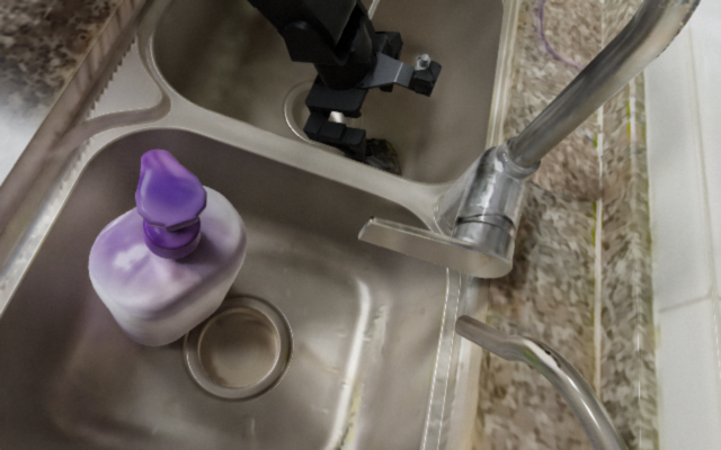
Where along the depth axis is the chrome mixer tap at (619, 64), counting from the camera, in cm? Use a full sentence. The z-distance from the camera to the chrome mixer tap at (619, 64) is 27.3 centimeters.
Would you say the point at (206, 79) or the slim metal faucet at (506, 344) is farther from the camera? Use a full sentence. Between the slim metal faucet at (506, 344) and the point at (206, 79), the one that lies farther from the camera is the point at (206, 79).
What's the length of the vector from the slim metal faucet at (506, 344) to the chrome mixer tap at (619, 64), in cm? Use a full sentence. A string stretched from the slim metal faucet at (506, 344) to the chrome mixer tap at (619, 64) would measure 17.9 centimeters.
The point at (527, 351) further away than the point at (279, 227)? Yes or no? no
